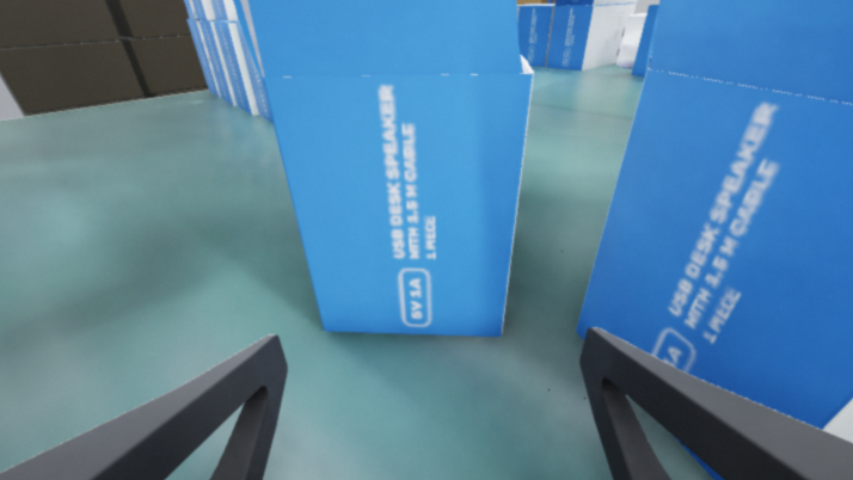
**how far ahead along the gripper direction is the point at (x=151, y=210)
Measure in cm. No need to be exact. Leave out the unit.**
19

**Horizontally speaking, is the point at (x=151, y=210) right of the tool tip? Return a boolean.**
false

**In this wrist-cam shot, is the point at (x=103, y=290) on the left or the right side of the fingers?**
left

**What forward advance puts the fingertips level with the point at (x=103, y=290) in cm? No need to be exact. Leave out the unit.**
9

